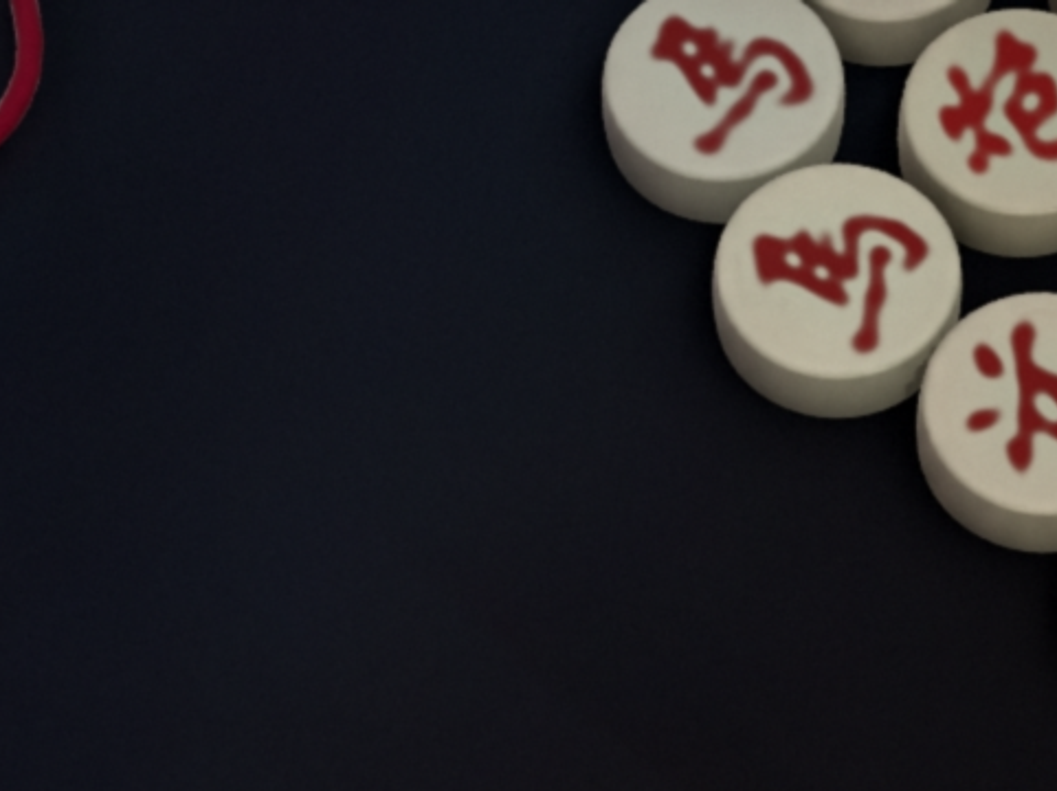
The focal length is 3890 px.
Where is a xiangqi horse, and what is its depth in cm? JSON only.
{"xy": [814, 310], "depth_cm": 41.1}
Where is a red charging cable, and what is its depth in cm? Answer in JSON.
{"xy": [1, 119], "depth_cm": 42.3}
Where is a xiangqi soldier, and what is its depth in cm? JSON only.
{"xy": [1018, 376], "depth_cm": 40.8}
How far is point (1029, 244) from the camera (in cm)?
42.3
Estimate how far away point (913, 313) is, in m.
0.411
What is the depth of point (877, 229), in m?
0.416
